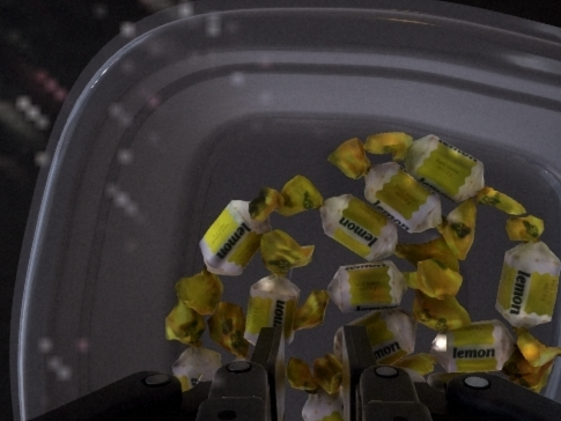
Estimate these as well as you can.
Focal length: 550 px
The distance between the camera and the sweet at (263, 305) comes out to 17 cm.
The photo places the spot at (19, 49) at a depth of 19 cm.
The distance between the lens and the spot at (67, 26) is 19 cm.
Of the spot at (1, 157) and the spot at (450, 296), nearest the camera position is the spot at (450, 296).
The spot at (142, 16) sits 18 cm from the camera.
